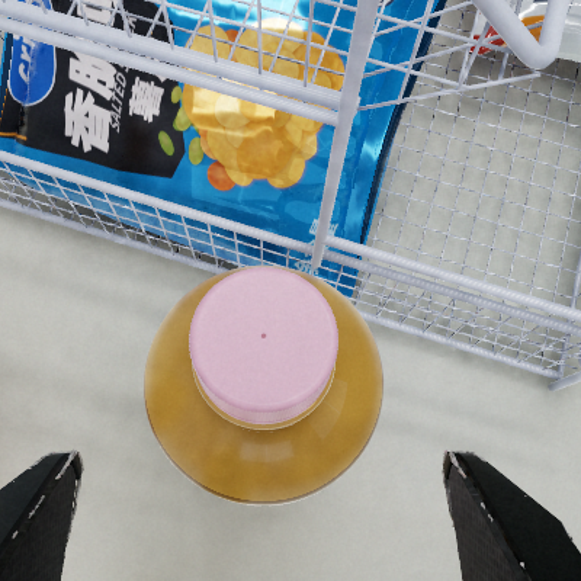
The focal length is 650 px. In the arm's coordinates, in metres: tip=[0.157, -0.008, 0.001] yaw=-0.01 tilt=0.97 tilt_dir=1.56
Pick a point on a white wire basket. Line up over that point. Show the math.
White wire basket: pixel (172, 53)
Going straight down, the gripper lands at: (264, 465)
Error right in the image ≈ -0.022 m
Error up in the image ≈ 0.092 m
Image right, in the arm's axes = (cos(yaw), sin(yaw)) = (cos(-0.01), sin(-0.01)) = (1.000, -0.010)
Image up, in the arm's axes = (-sin(yaw), cos(yaw)) = (0.010, 1.000)
Move = error right · image right + error up · image up = -0.022 · (1.000, -0.010) + 0.092 · (0.010, 1.000) = (-0.021, 0.092) m
Target = tip + move = (0.157, -0.008) + (-0.021, 0.092) = (0.136, 0.084) m
Distance to move = √((-0.021)² + 0.092²) = 0.094 m
Already lined up (within 0.02 m)? 0.094 ≥ 0.02, so no
